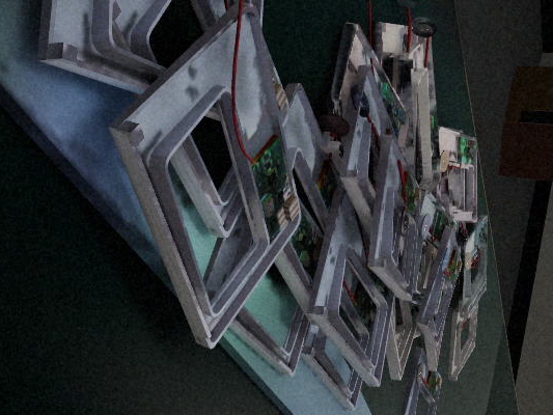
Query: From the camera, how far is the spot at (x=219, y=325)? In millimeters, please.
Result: 250 millimeters
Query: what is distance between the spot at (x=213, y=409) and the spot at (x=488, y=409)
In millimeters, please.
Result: 725 millimeters
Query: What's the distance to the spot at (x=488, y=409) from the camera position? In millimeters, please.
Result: 928 millimeters
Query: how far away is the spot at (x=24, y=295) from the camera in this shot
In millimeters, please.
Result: 186 millimeters
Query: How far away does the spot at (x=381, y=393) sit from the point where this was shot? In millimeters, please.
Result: 478 millimeters
